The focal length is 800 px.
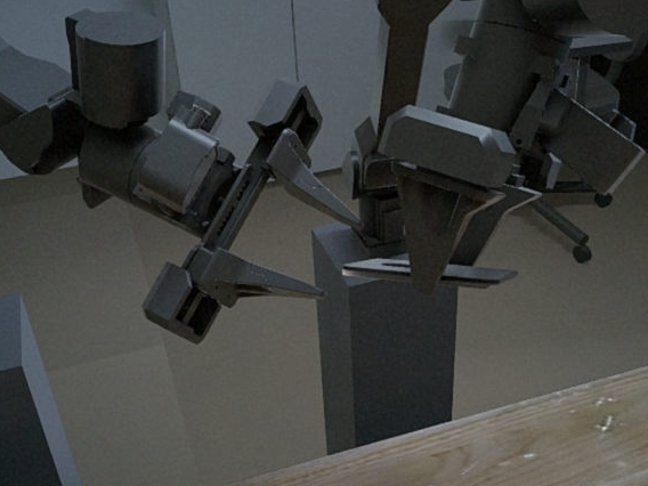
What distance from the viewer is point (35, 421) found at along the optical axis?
86.3 cm

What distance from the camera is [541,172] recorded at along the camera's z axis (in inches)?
20.32

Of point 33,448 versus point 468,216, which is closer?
point 468,216

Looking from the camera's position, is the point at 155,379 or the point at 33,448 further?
the point at 155,379

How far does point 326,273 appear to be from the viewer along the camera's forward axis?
99.5 cm

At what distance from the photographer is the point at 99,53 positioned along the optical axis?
1.647 feet

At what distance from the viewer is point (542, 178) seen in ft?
1.70

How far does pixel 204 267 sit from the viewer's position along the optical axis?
518mm

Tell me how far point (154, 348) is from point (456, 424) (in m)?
1.60

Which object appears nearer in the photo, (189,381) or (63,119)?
(63,119)

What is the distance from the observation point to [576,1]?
0.36m

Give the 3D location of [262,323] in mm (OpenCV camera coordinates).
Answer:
(-174, 229, 2268)

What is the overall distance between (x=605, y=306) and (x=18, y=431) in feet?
5.87

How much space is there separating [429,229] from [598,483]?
338 mm

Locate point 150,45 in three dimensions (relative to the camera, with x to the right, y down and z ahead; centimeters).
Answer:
(-11.1, -12.6, 50.9)

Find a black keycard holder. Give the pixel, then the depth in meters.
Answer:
(492, 276), 0.461 meters

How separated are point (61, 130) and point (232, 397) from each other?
5.044 feet

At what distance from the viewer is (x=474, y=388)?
6.561 ft
